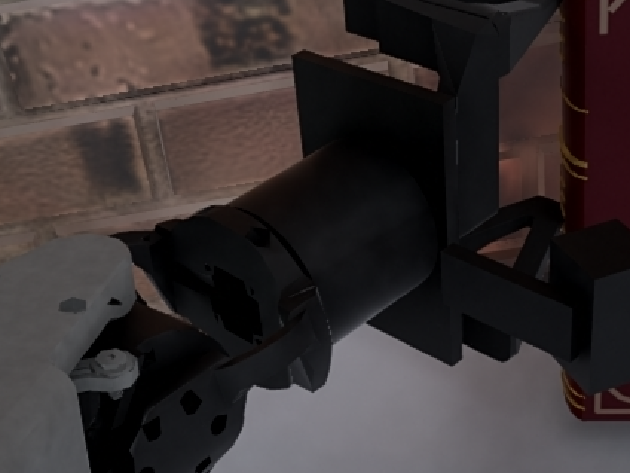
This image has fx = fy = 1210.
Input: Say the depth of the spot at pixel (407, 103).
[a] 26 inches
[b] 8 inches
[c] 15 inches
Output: [c] 15 inches
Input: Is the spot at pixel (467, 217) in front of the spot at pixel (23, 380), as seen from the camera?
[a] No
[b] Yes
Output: [a] No
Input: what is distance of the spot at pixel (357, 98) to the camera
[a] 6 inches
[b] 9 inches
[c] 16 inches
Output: [c] 16 inches
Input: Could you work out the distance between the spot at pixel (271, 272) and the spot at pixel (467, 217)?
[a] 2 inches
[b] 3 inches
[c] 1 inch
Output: [b] 3 inches
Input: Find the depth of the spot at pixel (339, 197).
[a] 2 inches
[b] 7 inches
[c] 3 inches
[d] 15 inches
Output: [d] 15 inches
